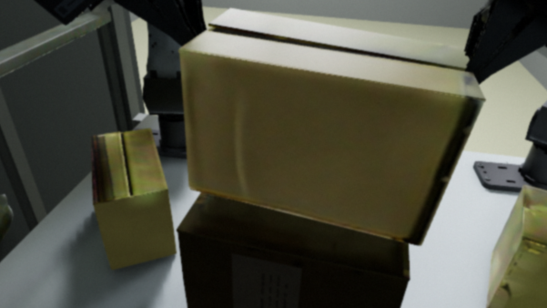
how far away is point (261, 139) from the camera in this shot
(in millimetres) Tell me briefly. 308 mm.
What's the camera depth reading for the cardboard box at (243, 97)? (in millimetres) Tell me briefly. Approximately 292 mm.
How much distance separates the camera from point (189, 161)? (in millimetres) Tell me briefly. Maybe 339 mm.
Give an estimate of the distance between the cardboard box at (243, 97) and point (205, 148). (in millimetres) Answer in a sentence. I get 61 mm.
